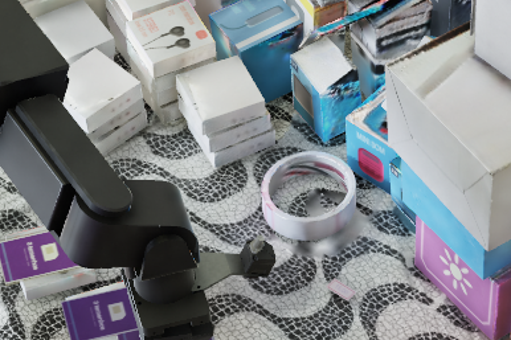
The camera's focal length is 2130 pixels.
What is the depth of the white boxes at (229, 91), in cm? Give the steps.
Physical span ≈ 7.7 cm
Opposite edges: (186, 106), (255, 83)
Apparent span = sqrt((255 - 186)^2 + (106 - 83)^2) = 73 px
Depth = focal length * physical span / apparent span = 2130 * 7.7 / 73 = 224.7 cm
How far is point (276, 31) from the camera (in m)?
2.30
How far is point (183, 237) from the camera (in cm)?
191.0
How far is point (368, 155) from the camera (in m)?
2.24
